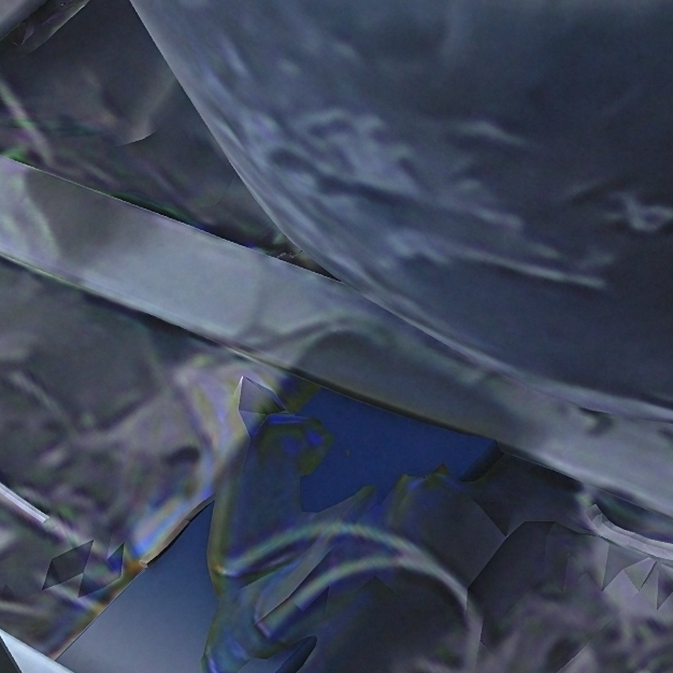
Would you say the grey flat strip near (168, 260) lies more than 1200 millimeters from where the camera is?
nope
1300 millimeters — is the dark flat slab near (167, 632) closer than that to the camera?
yep
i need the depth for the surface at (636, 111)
597 millimeters
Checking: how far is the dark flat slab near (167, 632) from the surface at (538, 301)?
153 millimeters
